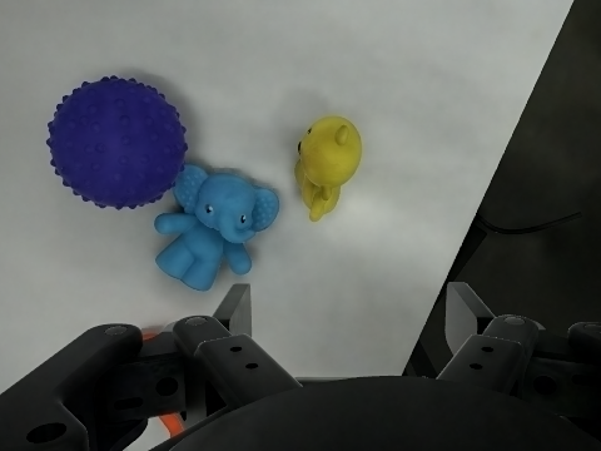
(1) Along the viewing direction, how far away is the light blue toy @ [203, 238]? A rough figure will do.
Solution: It's about 39 centimeters away.
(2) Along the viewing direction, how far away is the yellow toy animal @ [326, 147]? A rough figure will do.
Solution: It's about 33 centimeters away.
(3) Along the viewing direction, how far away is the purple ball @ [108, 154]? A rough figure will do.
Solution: It's about 32 centimeters away.
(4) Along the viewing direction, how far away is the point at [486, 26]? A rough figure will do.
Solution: It's about 39 centimeters away.
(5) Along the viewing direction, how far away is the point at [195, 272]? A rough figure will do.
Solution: It's about 40 centimeters away.
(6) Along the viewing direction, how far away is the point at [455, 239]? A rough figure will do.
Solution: It's about 42 centimeters away.
